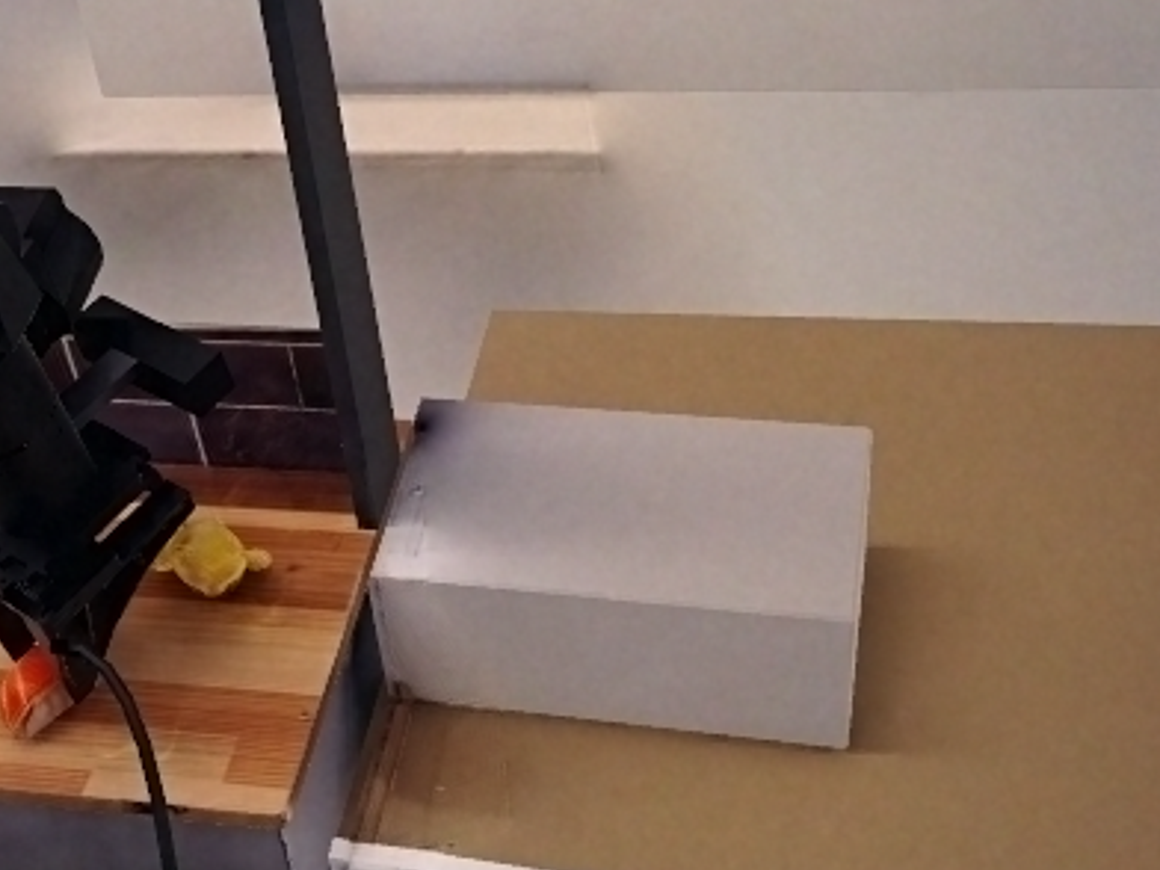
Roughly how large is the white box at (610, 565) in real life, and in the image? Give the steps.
Real span ≈ 26.5 cm
Edge pixels: (379, 545), (860, 588)
Apparent span = sqrt((860 - 379)^2 + (588 - 545)^2) = 483 px
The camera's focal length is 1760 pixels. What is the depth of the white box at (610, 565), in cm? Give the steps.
Depth = focal length * real span / apparent span = 1760 * 26.5 / 483 = 96.6 cm
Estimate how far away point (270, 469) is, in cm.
103.8
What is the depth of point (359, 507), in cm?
97.8
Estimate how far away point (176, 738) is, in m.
0.885
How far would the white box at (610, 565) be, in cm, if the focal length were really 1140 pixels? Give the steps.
Depth = focal length * real span / apparent span = 1140 * 26.5 / 483 = 62.5 cm
